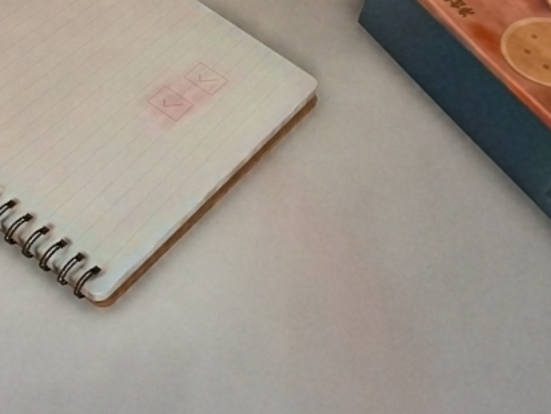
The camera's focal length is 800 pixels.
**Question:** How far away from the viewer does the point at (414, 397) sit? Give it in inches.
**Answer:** approximately 11.4 inches

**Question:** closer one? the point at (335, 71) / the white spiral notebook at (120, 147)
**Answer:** the white spiral notebook at (120, 147)

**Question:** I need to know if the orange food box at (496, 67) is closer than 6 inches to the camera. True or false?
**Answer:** false

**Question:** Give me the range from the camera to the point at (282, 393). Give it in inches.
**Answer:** approximately 11.0 inches

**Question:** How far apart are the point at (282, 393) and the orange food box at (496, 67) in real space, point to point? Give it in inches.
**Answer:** approximately 6.5 inches

